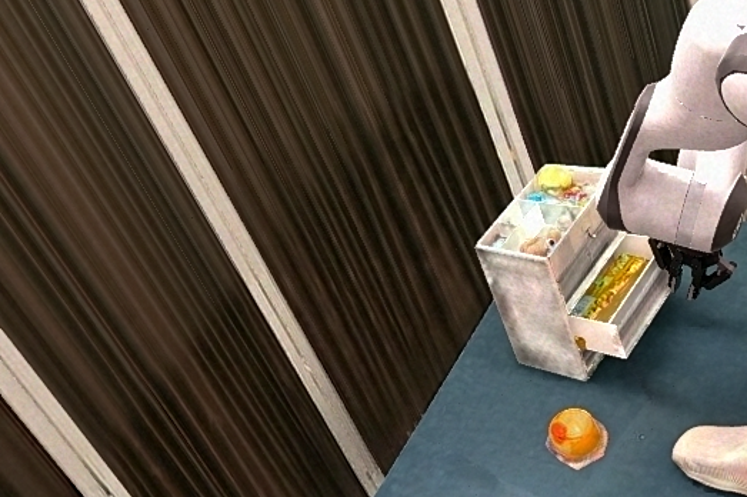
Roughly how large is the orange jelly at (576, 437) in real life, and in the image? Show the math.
Physical size ≈ 8.0 cm
Edges: (555, 417), (597, 458)
Size in the image = √((597 − 555)² + (458 − 417)²) = 59 px
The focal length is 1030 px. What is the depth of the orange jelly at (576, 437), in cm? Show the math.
Distance from the camera = focal length × physical size / size in the image = 1030 × 8.0 / 59 = 139.7 cm
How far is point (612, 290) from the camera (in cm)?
153.6
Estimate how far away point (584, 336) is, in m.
1.500
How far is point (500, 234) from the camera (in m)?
1.540
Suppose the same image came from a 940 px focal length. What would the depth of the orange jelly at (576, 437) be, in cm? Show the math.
Distance from the camera = focal length × physical size / size in the image = 940 × 8.0 / 59 = 127.5 cm
